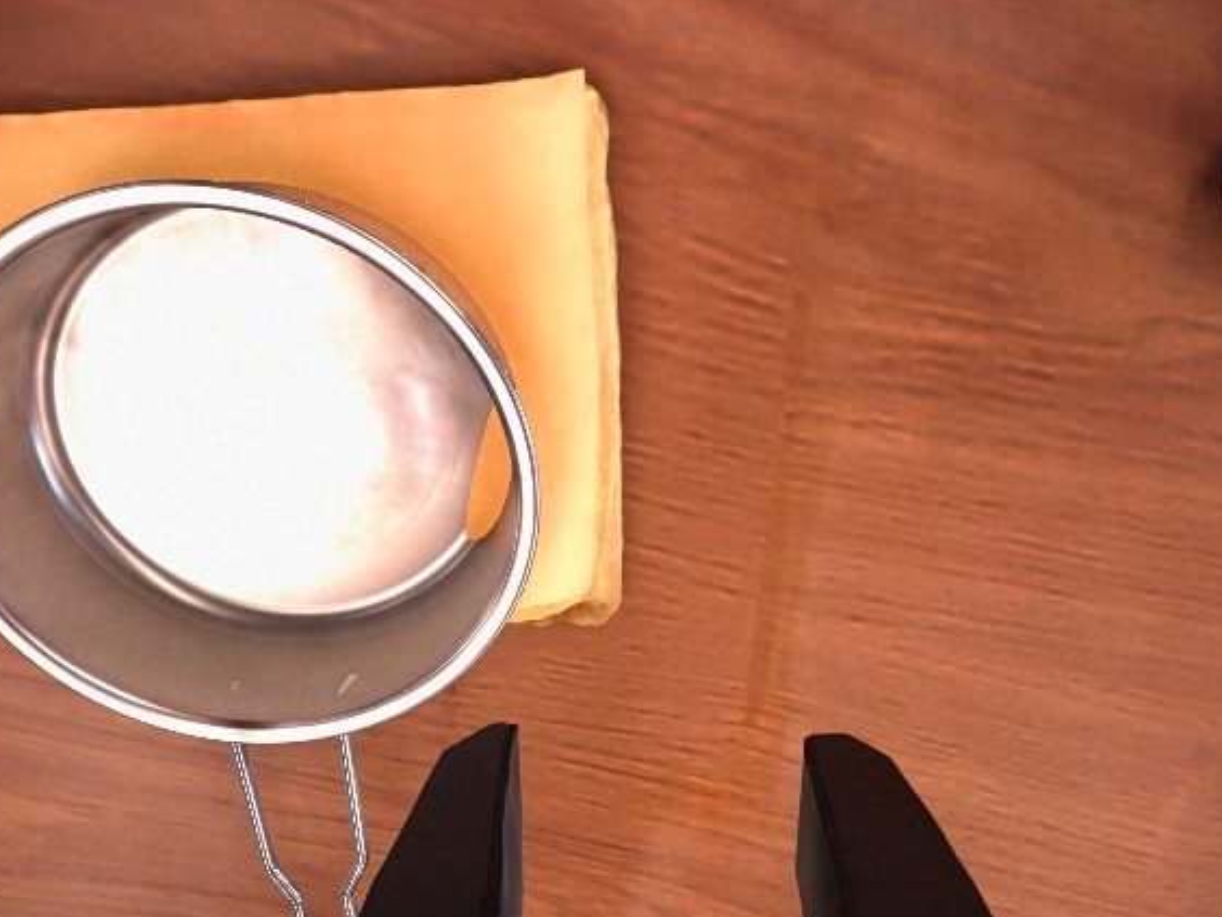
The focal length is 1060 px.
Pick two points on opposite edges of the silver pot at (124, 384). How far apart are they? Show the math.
Real span ~ 9.8 cm
Opposite edges: (0, 230), (454, 682)
Apparent span = sqrt((454 - 0)**2 + (682 - 230)**2) = 641 px
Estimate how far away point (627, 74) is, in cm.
17.6
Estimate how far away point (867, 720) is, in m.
0.228
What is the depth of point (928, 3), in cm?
17.3
